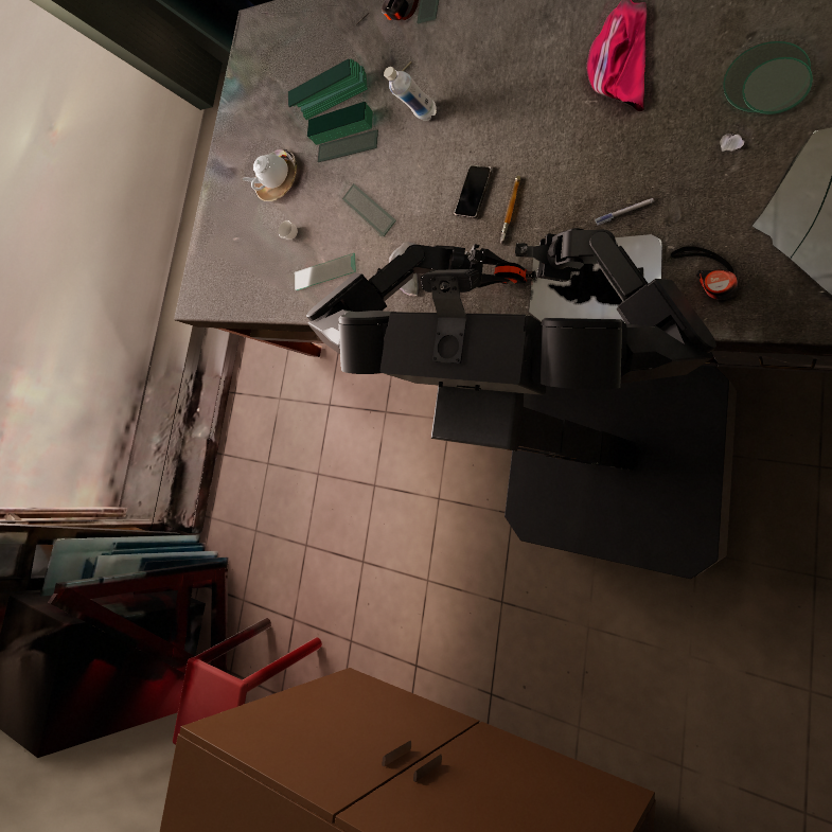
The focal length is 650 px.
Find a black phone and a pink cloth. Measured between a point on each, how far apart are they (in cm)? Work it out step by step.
Black phone: at (472, 209), depth ≈ 174.1 cm
Pink cloth: at (624, 60), depth ≈ 158.8 cm
Difference across the image ≈ 48.9 cm
Depth difference = 174.1 - 158.8 = 15.3 cm
Distance = √(difference across the image² + depth difference²) = √(48.9² + 15.3²) = 51.2 cm
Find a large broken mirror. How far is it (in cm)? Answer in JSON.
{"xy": [817, 220], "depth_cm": 129.9}
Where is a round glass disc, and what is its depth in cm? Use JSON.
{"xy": [778, 83], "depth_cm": 139.1}
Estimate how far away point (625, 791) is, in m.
1.816
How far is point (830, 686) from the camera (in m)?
1.718
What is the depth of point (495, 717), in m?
2.164
